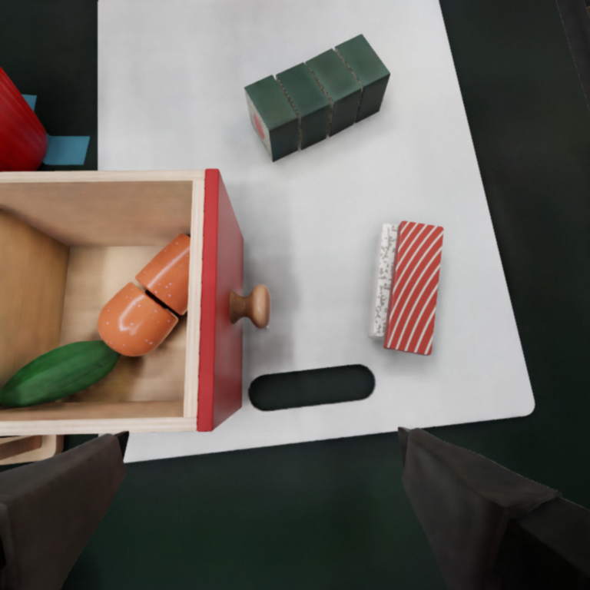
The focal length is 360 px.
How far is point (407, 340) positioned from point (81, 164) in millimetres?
264

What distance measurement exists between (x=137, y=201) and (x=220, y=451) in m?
0.153

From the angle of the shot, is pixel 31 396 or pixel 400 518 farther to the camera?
pixel 400 518

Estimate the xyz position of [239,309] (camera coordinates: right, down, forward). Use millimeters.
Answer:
(-29, 7, 187)

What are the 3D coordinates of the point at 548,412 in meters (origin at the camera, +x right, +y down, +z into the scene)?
(0.162, 0.075, 0.229)

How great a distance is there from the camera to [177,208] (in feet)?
0.621

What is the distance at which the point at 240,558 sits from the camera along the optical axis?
0.704ft

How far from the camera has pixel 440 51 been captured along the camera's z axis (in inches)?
10.95

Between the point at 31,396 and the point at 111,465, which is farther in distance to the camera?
the point at 31,396

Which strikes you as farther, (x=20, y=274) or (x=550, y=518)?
(x=20, y=274)

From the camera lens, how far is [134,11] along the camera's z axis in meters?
0.290

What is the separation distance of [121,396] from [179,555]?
0.102 m

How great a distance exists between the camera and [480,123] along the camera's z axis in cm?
27.1

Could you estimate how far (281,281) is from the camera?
0.243 metres

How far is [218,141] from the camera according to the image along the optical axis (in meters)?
0.265

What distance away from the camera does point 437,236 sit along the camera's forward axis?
0.707 ft

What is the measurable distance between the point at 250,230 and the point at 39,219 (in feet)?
0.400

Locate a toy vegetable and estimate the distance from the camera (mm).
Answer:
[51, 380], 185 mm
